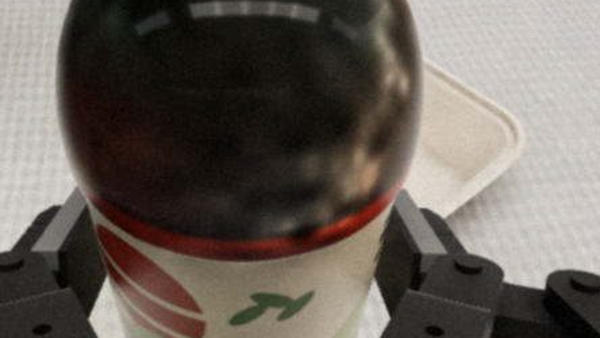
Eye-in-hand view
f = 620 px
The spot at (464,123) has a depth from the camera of 382 mm.
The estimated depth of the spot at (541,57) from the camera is 481 mm.
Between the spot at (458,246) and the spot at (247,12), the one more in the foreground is the spot at (247,12).
